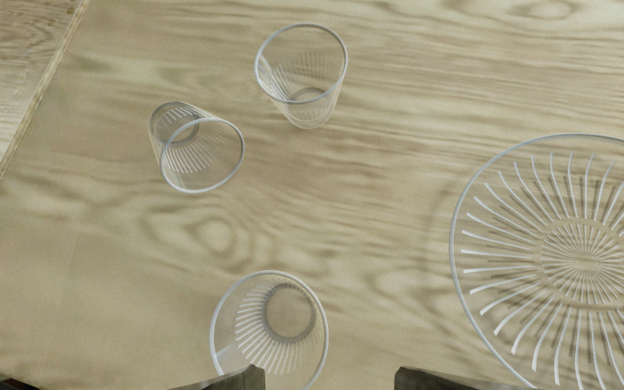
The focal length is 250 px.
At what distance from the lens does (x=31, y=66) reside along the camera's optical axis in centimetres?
38.4

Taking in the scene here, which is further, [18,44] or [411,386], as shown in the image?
[18,44]

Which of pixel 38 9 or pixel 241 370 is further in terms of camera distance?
pixel 38 9

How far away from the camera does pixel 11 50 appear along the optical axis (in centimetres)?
39.8

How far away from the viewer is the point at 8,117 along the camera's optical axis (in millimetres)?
365

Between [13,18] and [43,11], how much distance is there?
2.13 inches

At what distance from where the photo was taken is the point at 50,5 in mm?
412

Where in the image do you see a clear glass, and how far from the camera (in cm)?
(289, 59), 27.6 cm

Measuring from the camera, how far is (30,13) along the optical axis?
0.413 metres

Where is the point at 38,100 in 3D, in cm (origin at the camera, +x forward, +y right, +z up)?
(37.1, -40.1, 13.9)

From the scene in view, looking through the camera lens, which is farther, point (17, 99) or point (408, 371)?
point (17, 99)

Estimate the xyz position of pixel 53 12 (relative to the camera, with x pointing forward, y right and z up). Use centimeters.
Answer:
(40.7, -41.4, 29.3)

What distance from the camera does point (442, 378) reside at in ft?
0.198

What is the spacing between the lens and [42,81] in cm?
37.4

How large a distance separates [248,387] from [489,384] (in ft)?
0.186

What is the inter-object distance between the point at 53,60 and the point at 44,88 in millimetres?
47

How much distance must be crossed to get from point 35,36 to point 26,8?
0.069 m

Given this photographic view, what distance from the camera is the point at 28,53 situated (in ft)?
1.284
